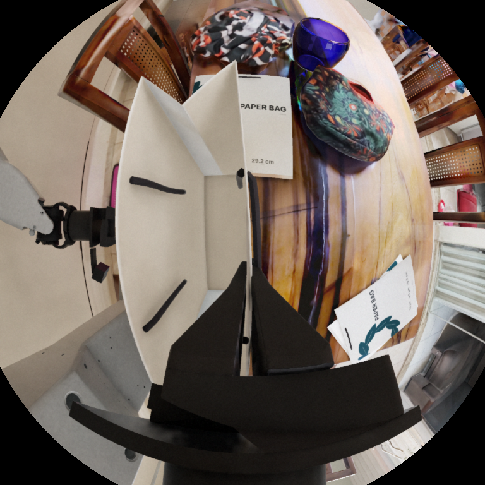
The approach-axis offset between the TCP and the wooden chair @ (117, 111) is 21.7 cm.
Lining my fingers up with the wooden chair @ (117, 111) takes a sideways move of 22.4 cm to the left.
